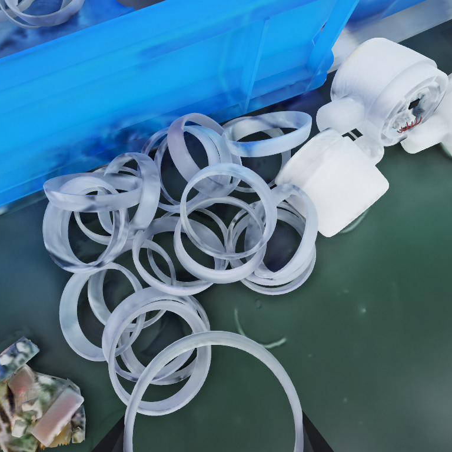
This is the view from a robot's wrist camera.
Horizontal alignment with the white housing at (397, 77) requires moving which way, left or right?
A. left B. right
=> B. right
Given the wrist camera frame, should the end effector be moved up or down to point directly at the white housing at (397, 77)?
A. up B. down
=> A. up
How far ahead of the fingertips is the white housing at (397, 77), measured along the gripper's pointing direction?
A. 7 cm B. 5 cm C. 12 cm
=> C. 12 cm
